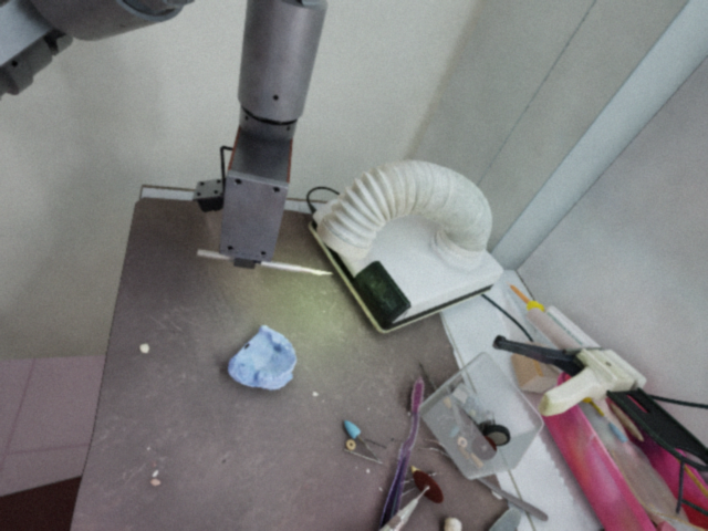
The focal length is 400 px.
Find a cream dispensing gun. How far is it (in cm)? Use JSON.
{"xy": [584, 361], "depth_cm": 45.5}
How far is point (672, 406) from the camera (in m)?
0.459
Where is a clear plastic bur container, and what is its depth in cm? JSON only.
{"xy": [460, 438], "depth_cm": 39.4}
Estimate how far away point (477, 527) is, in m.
0.387
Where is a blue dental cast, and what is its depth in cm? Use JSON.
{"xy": [271, 351], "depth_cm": 43.6}
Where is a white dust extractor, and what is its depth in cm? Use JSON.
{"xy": [392, 258], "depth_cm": 50.9}
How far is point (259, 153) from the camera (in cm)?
30.4
